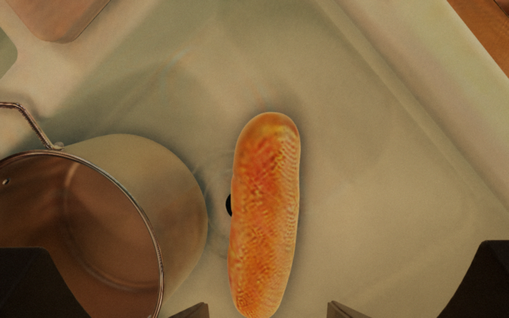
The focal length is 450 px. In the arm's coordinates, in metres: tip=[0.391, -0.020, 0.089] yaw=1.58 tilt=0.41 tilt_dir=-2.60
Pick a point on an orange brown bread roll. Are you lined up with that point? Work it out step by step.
Orange brown bread roll: pixel (255, 271)
Spot straight below the gripper: (300, 232)
Gap right in the picture: about -0.017 m
Gap up in the picture: about -0.010 m
Picture right, in the arm's axes = (cos(yaw), sin(yaw)) = (cos(1.58), sin(1.58)) = (-0.009, 1.000)
Picture up, in the arm's axes = (-sin(yaw), cos(yaw)) = (-1.000, -0.009)
Move = gap right * picture right + gap up * picture up = -0.017 * (-0.009, 1.000) + (-0.010) * (-1.000, -0.009) = (0.010, -0.017) m
Goal = tip + move = (0.391, -0.020) + (0.010, -0.017) = (0.401, -0.037) m
Distance to move = sqrt(0.010^2 + (-0.017)^2) = 0.01972 m
Lined up (within 0.02 m)? 0.01972 < 0.02, so yes
